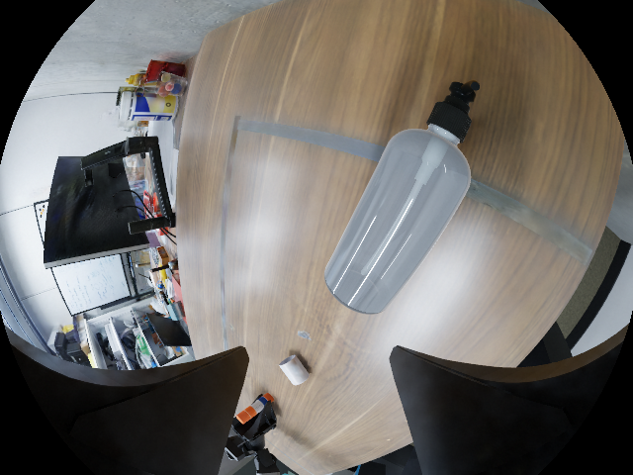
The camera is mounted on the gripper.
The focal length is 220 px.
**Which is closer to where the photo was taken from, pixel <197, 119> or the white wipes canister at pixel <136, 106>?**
Pixel <197, 119> is nearer.

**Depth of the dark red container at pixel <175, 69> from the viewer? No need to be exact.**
Maybe 51cm.

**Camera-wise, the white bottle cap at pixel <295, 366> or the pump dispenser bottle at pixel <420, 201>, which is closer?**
It looks like the pump dispenser bottle is nearer.

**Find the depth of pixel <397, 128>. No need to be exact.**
Depth: 18cm.

